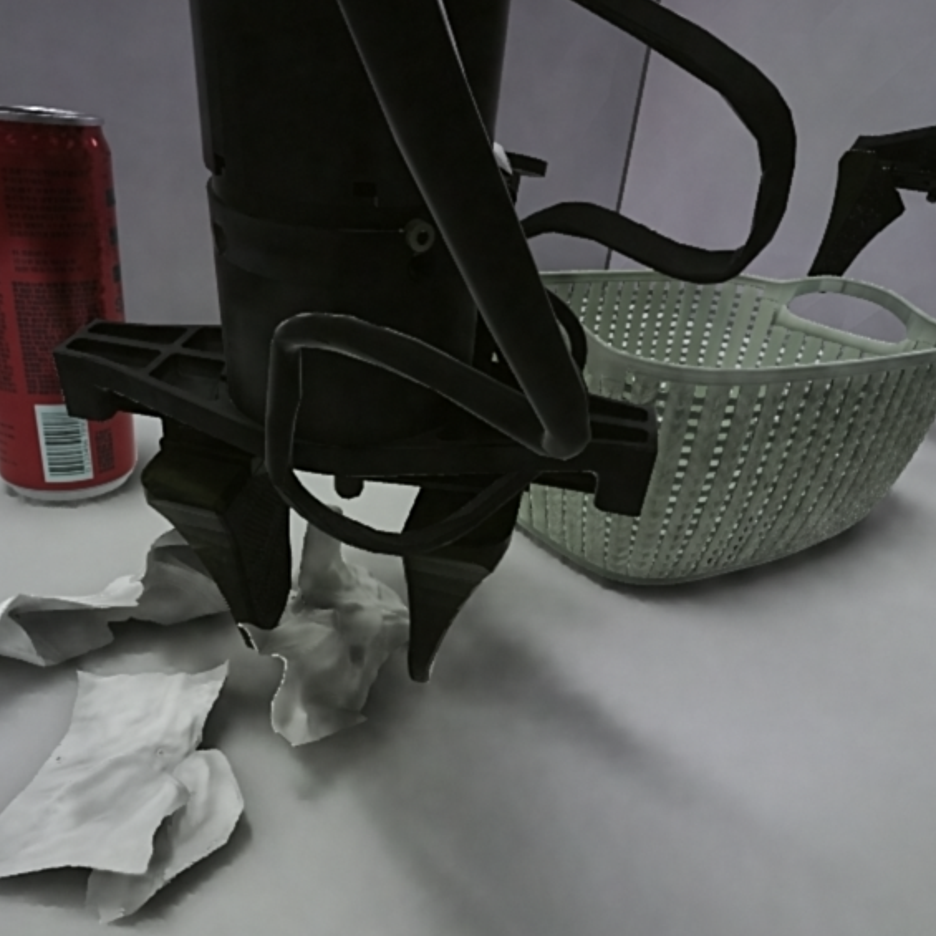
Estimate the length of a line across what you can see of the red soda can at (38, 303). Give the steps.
Physical size ≈ 14.5 cm
Endpoints: (22, 107), (55, 500)
Apparent size = √((55 - 22)² + (500 - 107)²) = 394 px
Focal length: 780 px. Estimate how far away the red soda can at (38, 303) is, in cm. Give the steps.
Depth = focal length · physical size / apparent size = 780 · 14.5 / 394 = 28.7 cm
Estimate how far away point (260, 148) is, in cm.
13.1
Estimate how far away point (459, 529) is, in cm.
16.5
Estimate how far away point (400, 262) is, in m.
0.142
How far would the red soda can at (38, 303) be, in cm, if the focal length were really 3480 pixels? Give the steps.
Depth = focal length · physical size / apparent size = 3480 · 14.5 / 394 = 128.1 cm
